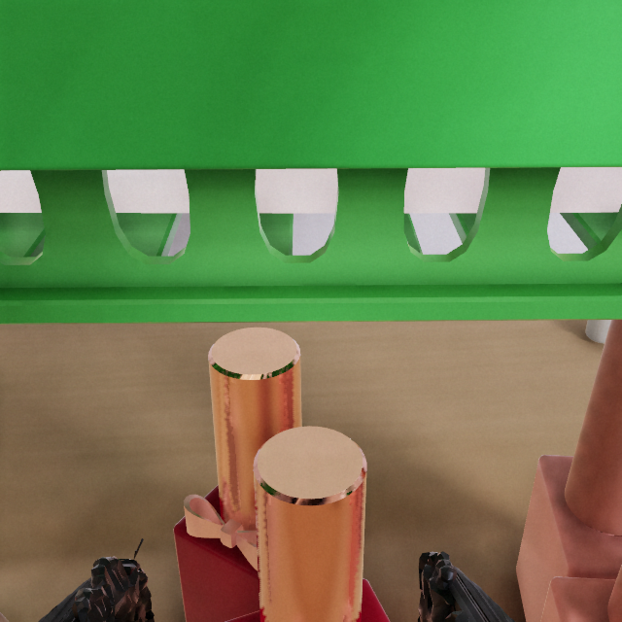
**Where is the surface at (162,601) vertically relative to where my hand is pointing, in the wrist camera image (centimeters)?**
down: 6.0

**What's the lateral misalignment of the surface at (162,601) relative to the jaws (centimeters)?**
left: 3.0

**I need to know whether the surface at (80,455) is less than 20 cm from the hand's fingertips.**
Yes.

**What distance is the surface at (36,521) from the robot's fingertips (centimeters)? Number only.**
12.3

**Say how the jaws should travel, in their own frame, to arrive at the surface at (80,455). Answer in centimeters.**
left: 6.3, down: 5.3, forward: 11.1

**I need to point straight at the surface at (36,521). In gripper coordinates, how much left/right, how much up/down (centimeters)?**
left: 6.8, down: 5.7

